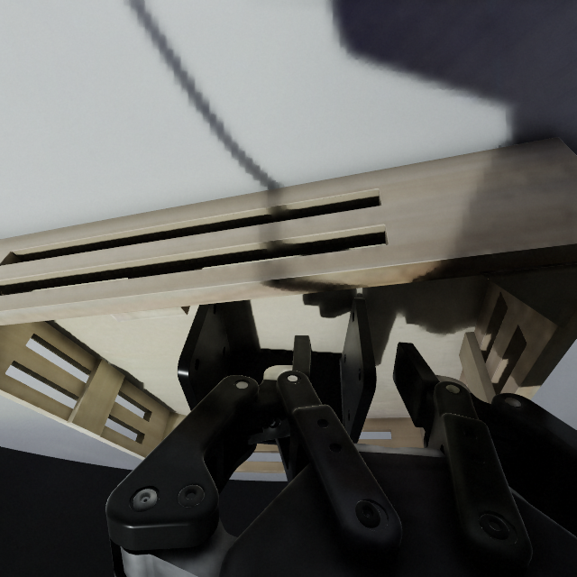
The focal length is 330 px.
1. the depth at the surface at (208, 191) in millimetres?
about 142 mm
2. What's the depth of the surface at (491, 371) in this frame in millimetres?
about 181 mm
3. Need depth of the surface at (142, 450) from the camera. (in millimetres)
about 310 mm
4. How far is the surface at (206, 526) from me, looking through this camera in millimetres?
about 71 mm
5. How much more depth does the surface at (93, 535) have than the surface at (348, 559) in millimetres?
about 739 mm
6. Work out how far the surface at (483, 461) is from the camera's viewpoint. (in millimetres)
about 83 mm
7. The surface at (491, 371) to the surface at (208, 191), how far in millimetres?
about 175 mm
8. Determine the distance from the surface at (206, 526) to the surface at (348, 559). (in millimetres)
about 30 mm
